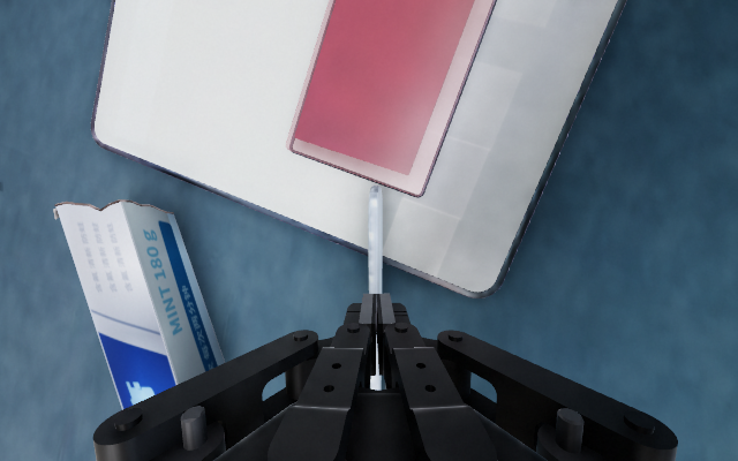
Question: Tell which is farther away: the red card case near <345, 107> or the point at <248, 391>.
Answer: The red card case near <345, 107>.

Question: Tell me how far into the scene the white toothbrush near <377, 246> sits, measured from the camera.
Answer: 6.3 inches.

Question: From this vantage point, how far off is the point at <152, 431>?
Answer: 2.5 inches.

